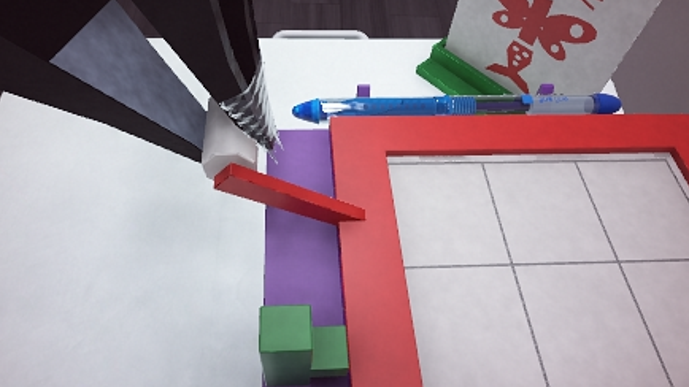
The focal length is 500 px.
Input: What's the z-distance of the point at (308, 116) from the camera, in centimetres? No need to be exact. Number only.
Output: 22
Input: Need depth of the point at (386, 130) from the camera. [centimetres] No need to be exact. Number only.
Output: 20
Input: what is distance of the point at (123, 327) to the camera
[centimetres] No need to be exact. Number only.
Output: 27
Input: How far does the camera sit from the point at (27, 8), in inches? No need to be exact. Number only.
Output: 5
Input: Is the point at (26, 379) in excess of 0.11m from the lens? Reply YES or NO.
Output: YES.
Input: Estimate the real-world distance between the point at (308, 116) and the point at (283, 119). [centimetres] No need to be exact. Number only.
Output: 15
